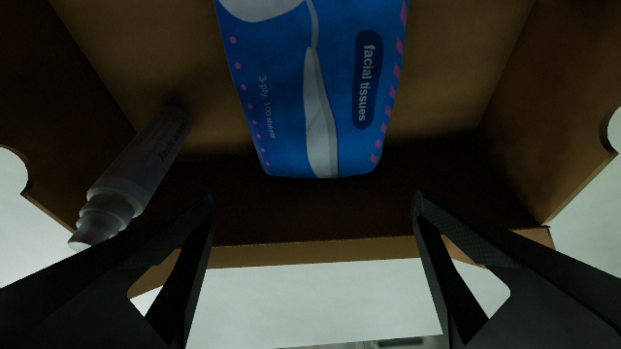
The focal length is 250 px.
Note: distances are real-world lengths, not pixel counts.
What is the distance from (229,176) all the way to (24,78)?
12.6 centimetres

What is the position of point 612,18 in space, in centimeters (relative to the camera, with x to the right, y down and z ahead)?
(13.6, -7.0, 11.0)

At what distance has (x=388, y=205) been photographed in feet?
0.574

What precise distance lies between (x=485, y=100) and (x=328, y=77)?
5.41 inches

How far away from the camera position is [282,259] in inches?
11.92

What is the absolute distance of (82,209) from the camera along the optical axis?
12.2 centimetres

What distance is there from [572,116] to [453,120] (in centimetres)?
7.8

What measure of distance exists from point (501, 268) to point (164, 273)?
26.7 cm

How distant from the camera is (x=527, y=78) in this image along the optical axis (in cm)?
15.6

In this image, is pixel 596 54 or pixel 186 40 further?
pixel 186 40

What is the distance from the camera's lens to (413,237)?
29.8 cm

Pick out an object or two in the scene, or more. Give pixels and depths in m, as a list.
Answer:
- small white spray bottle [128,184]: 0.133 m

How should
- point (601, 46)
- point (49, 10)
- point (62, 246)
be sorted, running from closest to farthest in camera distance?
point (601, 46), point (49, 10), point (62, 246)

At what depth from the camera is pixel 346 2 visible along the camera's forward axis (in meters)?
0.114

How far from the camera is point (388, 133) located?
0.212m

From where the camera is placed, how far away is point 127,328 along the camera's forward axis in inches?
2.58

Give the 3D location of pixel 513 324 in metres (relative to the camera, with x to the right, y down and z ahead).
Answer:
(0.053, 0.039, 0.065)

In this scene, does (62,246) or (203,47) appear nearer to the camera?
(203,47)
